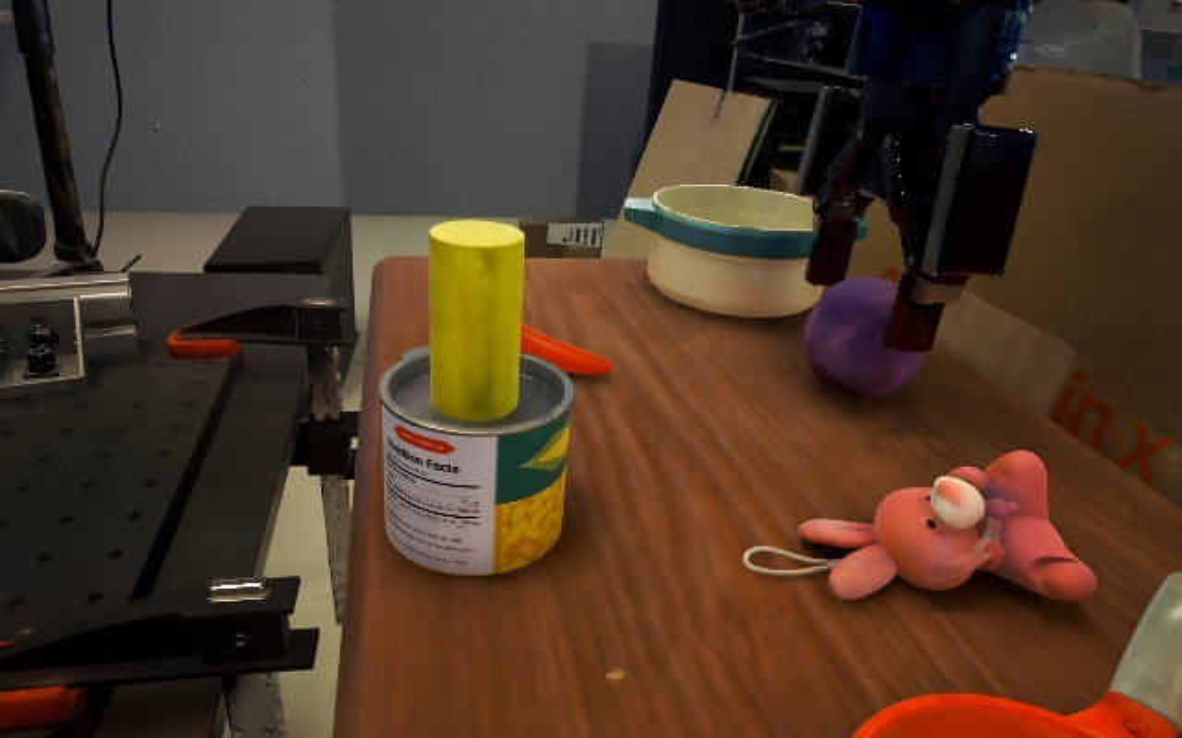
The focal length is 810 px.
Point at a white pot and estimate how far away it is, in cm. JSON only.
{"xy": [750, 255], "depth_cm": 49.1}
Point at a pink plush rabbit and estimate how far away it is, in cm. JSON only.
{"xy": [974, 502], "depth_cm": 27.3}
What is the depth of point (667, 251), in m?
0.522
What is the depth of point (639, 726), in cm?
22.1
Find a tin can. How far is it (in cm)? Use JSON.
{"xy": [468, 493], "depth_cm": 25.6}
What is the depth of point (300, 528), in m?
1.506
